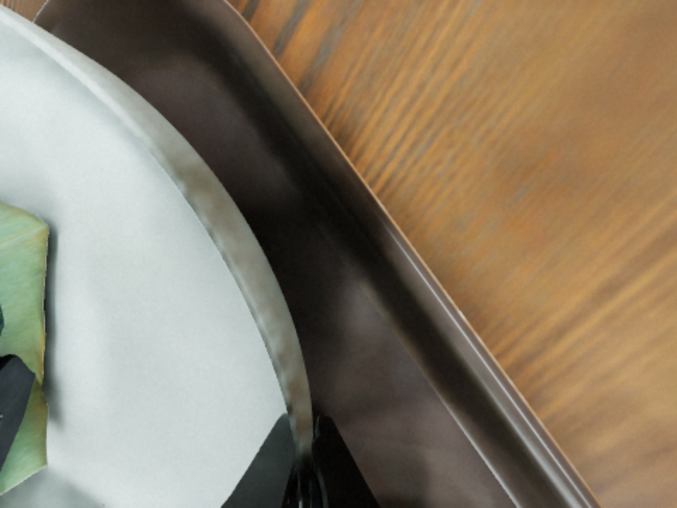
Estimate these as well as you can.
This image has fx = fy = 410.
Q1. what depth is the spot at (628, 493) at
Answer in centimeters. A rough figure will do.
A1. 8 cm.

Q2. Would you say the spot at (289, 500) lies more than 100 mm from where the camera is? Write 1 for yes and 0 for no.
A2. 0

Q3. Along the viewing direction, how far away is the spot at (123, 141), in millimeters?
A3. 87 mm.

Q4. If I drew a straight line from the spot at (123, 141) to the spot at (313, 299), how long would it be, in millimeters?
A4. 56 mm.

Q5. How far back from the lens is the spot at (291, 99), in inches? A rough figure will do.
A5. 3 in.

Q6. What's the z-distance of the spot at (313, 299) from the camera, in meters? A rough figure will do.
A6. 0.10 m.

